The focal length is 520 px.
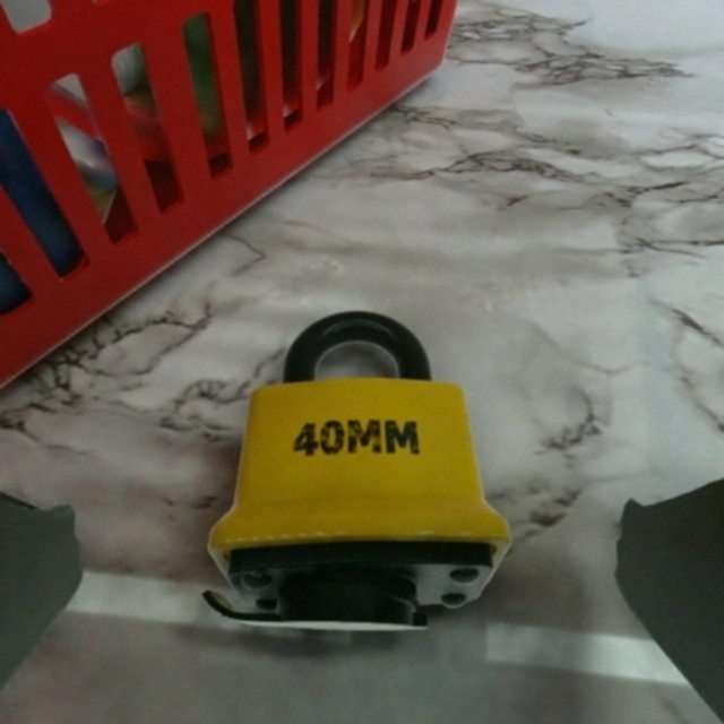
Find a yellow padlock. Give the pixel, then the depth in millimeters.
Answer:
(320, 480), 89 millimeters

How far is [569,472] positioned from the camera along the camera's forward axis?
119 mm

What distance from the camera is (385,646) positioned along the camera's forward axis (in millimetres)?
99

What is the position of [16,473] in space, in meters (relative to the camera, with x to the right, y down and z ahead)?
(-0.079, 0.025, 0.120)

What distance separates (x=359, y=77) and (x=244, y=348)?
0.322 feet

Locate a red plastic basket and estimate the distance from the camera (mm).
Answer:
(398, 55), 178 mm

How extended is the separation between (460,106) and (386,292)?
0.328ft

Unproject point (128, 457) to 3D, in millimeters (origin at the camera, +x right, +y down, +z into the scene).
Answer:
(-54, 22, 121)

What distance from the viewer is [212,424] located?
126mm

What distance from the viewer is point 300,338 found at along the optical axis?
0.122m

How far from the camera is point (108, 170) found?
0.410ft

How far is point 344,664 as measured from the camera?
0.321ft

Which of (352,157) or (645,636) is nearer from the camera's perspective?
(645,636)

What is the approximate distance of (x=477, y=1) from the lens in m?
0.254

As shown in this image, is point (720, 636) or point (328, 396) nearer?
point (720, 636)

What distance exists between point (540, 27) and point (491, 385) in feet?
0.644

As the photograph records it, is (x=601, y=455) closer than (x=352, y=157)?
Yes

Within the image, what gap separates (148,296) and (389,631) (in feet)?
0.354

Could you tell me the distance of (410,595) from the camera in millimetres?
84
